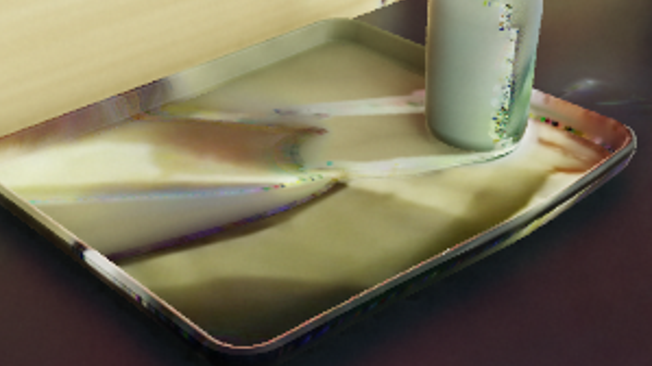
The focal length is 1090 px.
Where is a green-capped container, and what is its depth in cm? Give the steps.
Pixel: (483, 25)
Opposite edges: (425, 49), (533, 62)
Size in pixels = sqrt((533 - 425)^2 + (62 - 49)^2) = 109 px
Physical size: about 3.8 cm
Distance = focal length * physical size / size in pixels = 1090 * 3.8 / 109 = 38.0 cm
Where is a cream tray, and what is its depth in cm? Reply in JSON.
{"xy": [330, 184], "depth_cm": 38.4}
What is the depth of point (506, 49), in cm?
37.0
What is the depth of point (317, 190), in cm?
38.0
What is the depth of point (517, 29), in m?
0.367
